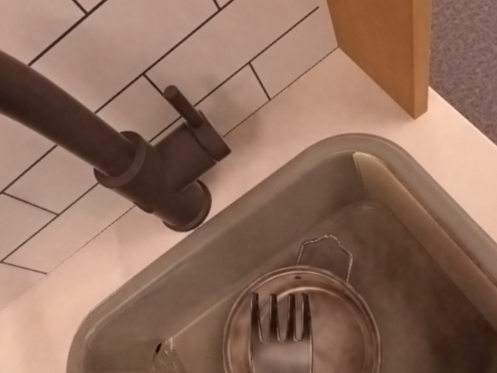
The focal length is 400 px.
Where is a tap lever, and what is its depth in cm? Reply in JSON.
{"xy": [181, 104], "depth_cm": 18.9}
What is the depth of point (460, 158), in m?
0.209
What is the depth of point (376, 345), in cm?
23.0
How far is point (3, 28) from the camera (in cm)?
15.6
